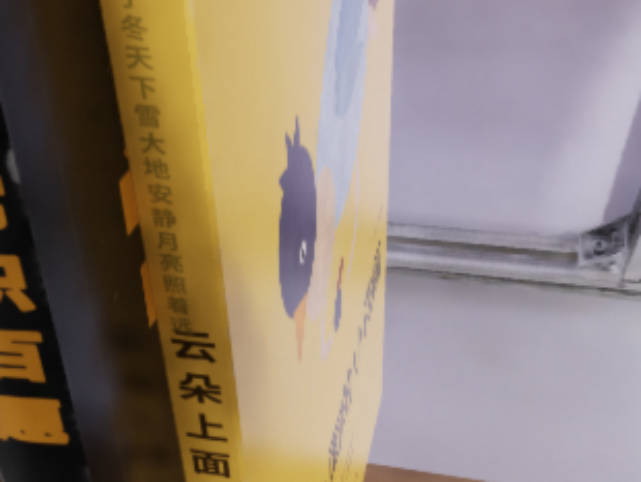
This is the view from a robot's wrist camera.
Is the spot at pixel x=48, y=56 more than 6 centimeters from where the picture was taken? Yes
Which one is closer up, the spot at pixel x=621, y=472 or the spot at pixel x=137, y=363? That would be the spot at pixel x=137, y=363.
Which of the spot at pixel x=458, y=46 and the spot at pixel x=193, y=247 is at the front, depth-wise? the spot at pixel x=193, y=247
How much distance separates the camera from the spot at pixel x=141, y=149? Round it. Maybe 10 centimeters.
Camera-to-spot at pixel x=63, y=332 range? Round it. It's roughly 9 centimeters from the lens.
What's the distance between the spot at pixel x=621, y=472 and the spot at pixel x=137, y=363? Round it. That's roughly 48 centimeters.
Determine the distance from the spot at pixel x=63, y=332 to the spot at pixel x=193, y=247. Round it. About 2 centimeters apart.
